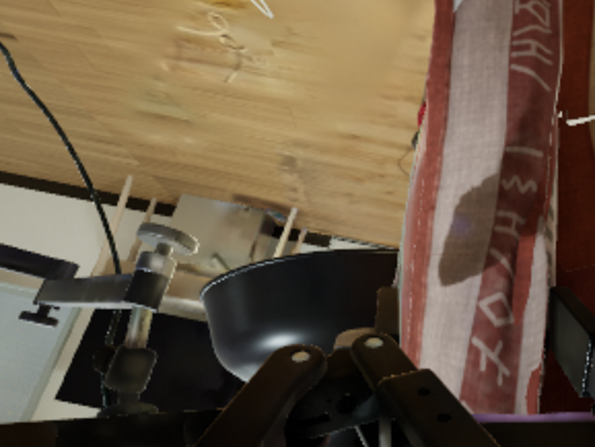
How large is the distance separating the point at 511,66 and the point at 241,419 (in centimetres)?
16.9

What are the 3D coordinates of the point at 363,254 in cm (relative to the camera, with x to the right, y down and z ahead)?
(4.4, 2.0, 28.0)

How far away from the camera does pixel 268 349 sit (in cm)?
29.1

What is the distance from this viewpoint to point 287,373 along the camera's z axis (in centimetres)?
10.8

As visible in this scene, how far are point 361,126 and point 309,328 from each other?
1.862m

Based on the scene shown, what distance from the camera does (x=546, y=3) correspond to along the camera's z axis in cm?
18.9

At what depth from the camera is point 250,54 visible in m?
1.867

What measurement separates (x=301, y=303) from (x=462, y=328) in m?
0.137

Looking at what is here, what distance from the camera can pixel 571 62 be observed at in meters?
0.255

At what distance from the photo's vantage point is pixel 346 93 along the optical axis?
6.146ft

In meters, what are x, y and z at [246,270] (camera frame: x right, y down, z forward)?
(-0.027, 0.031, 0.301)

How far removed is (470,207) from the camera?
6.76 inches

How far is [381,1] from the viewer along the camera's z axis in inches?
55.47

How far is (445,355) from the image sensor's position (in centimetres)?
16.0

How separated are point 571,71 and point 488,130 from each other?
0.129m

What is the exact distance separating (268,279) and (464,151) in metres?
0.153

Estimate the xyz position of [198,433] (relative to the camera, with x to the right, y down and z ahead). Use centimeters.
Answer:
(-6.7, 15.8, 36.1)
